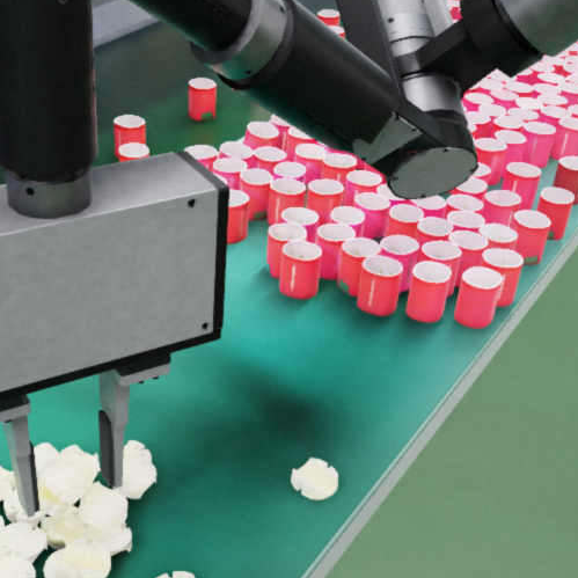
* **est. distance the loose white insert at (x=103, y=502) to pixel (x=487, y=23):** 36 cm
* **pixel (x=411, y=108) distance from pixel (x=185, y=95):** 57 cm
* **depth reading for pixel (x=115, y=194):** 42 cm
* **Euclidean distance pixel (x=21, y=263) to pixel (x=200, y=563):** 22 cm
* **excess range of the loose white insert at (x=103, y=502) relative to pixel (x=21, y=263):** 14 cm
* **depth at pixel (x=185, y=95):** 112 cm
* **less depth (pixel (x=143, y=297) vs pixel (x=200, y=563)):** pixel (x=143, y=297)
